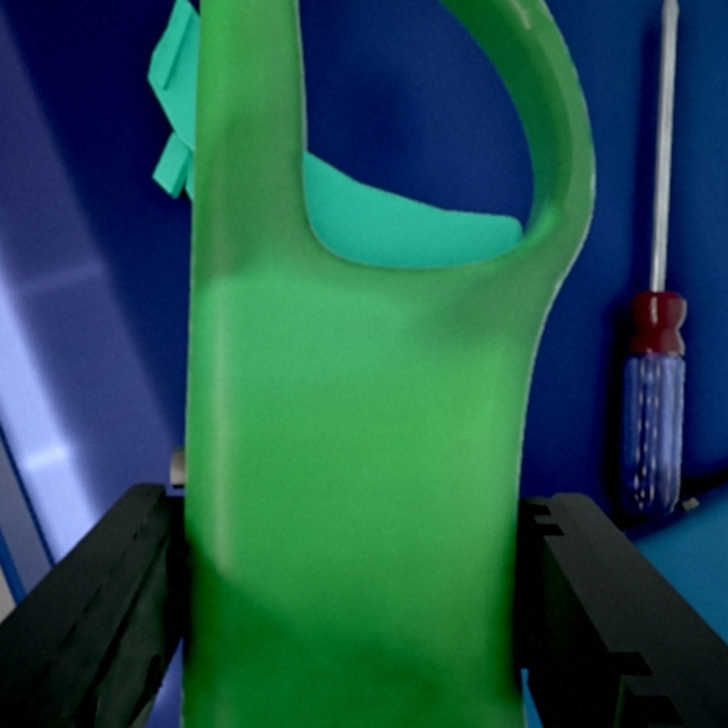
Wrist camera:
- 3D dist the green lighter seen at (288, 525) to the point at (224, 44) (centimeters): 4.9
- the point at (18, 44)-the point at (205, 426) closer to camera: point at (205, 426)
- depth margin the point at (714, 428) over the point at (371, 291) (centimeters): 10.4
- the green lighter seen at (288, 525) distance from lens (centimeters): 6.0
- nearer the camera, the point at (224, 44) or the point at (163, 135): point at (224, 44)
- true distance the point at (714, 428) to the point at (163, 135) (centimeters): 16.1
